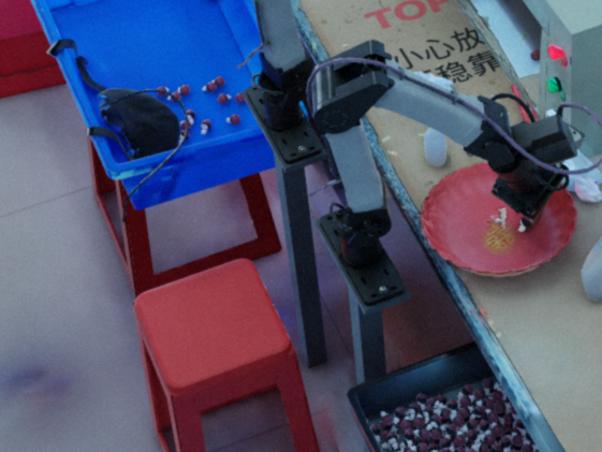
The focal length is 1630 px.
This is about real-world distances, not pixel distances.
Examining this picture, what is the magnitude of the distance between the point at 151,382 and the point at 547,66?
990 millimetres

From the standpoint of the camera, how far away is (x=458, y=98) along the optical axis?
2386mm

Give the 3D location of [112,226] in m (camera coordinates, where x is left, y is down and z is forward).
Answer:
(0.421, 0.000, 3.629)

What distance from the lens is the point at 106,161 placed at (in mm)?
2974

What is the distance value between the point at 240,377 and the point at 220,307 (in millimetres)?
139

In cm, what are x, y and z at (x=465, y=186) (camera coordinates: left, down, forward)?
(-27.3, -6.6, 271.5)

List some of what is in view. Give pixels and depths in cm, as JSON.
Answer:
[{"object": "black bag", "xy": [144, 129], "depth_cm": 310.9}]

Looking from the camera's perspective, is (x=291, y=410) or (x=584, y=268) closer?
(x=584, y=268)

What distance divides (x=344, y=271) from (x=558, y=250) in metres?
0.344

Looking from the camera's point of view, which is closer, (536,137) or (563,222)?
(536,137)

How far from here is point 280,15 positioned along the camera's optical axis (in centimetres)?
266.2

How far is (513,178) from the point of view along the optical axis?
249.4cm

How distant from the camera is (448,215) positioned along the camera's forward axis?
2.690 m

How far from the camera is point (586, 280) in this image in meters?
2.537

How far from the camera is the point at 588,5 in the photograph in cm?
259.5

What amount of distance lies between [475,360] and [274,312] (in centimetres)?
38.3

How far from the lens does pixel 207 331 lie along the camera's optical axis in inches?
114.20

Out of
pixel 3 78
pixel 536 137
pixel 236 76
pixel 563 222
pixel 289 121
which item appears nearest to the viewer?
pixel 536 137
